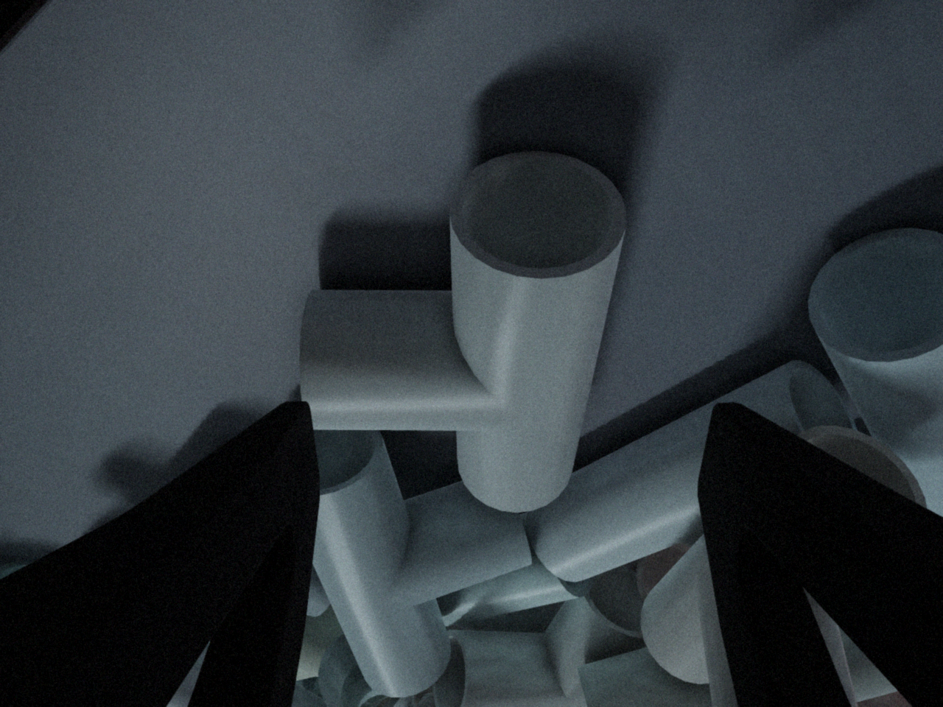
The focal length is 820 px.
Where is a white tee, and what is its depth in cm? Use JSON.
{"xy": [485, 360], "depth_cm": 12.4}
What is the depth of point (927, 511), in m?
0.064
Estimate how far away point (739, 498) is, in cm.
8.6
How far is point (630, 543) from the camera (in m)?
0.178
